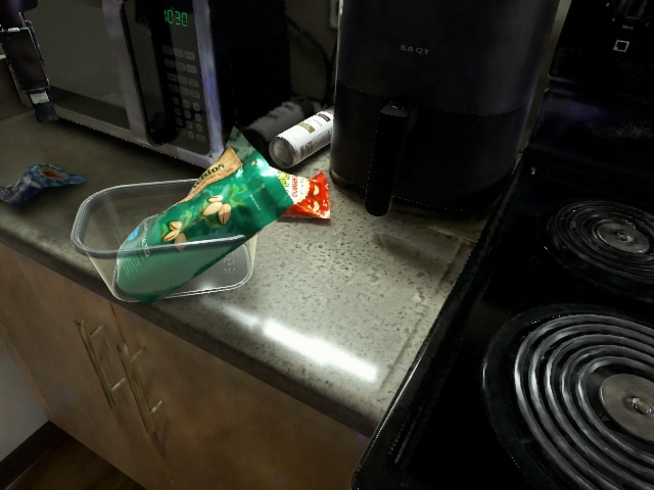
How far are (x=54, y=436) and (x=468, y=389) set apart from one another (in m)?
1.285

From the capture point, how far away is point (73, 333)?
77.6 centimetres

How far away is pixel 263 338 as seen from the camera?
0.478 meters

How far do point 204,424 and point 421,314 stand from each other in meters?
0.386

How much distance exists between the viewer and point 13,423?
44.66 inches

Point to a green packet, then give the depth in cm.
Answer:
(224, 195), 49.0 cm

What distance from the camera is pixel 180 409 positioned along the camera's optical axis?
716 millimetres

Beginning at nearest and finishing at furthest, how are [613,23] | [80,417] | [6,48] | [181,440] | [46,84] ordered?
[6,48]
[46,84]
[613,23]
[181,440]
[80,417]

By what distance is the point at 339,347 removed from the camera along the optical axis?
47.2 cm

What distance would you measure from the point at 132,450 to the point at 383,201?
76.8cm

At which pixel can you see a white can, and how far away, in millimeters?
(279, 146), 744 millimeters

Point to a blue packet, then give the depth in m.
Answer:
(38, 176), 0.669 m

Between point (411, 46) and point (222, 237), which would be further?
point (411, 46)

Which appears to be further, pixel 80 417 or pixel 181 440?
pixel 80 417

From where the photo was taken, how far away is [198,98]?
62.3 centimetres

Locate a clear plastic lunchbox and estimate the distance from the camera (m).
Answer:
(98,240), 0.524 m

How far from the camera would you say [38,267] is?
2.300 feet

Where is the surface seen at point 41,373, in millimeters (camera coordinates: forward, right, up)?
(1004, -605, -272)

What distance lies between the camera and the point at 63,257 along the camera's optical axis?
569 mm

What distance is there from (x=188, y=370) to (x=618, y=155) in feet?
2.124

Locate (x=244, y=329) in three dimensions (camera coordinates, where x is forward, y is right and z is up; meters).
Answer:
(0.487, -0.085, -0.087)
